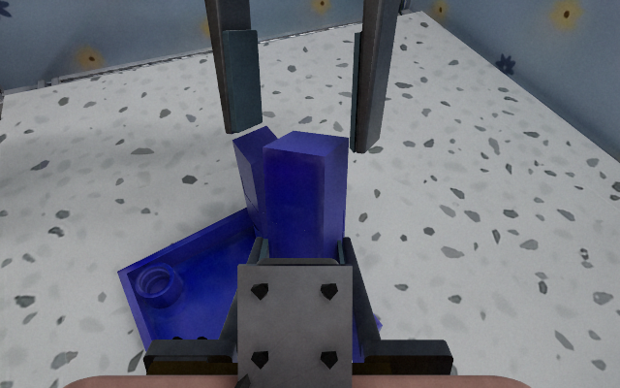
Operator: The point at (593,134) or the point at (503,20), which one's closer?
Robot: the point at (593,134)
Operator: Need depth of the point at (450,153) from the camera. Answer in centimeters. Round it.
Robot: 45 cm
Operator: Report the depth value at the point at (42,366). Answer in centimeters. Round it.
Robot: 29 cm
